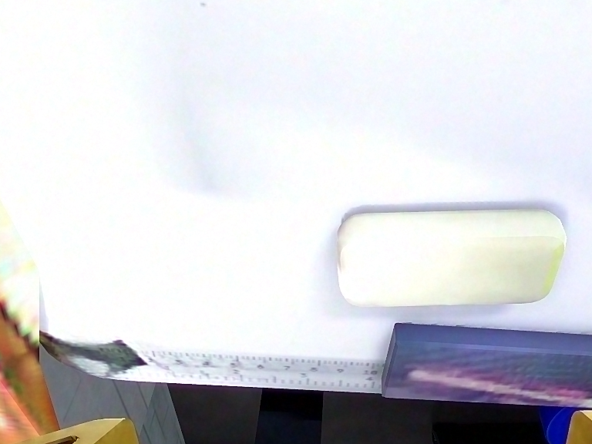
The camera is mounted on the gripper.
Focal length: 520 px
Gripper needs to go left or right to reach the cream rounded block?
right

After a 0.07 m push forward along its pointing axis, is the end effector still shy of the cream rounded block?
no

Vertically, in the gripper's view, how far is the cream rounded block from the jaws' center line? Round it.
up by 0.01 m

